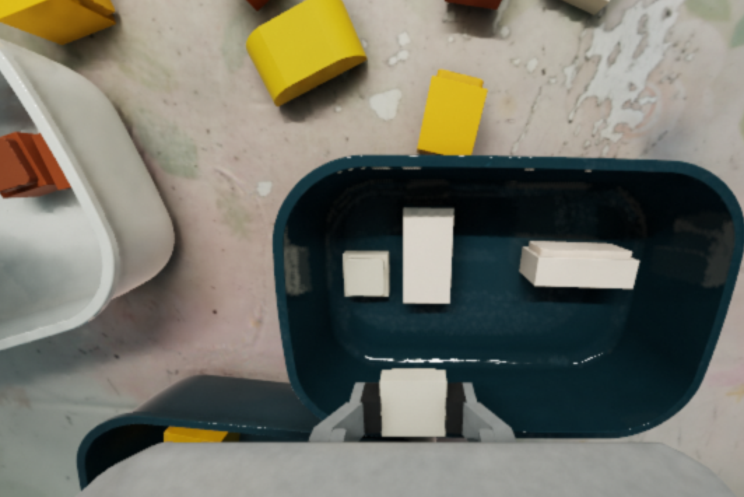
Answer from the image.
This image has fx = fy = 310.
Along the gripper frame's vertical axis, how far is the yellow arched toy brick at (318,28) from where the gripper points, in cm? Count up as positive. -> 18.6
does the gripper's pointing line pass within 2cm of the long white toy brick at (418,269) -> no
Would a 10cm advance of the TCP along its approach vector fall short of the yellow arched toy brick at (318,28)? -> no
